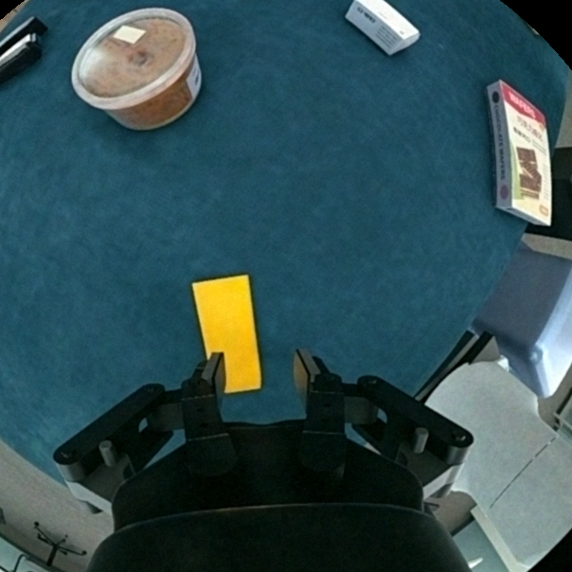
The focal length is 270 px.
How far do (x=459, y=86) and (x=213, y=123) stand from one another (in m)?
0.27

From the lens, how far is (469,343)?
272mm

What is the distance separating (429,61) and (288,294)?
0.29 m

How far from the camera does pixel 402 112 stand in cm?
20.2

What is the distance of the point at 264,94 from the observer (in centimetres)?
18.3

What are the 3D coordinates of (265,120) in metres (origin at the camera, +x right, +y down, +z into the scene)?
(-0.013, -0.131, 0.188)

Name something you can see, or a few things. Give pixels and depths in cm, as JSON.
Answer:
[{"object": "small white box", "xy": [387, 40], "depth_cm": 16.9}, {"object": "yellow strip", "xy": [228, 305], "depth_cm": 21.2}]

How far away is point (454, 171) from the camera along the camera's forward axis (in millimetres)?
222

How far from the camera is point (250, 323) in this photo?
218mm

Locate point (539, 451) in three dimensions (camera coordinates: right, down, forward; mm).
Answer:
(229, 132, 132)

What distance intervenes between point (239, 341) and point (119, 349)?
111mm

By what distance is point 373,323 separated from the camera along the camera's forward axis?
240 mm

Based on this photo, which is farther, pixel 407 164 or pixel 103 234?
pixel 407 164

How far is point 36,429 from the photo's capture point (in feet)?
0.67

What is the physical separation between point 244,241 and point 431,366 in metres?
0.24

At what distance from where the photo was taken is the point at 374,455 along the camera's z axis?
0.210 ft

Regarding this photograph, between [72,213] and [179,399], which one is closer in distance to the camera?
[179,399]

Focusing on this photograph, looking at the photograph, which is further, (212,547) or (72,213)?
(72,213)
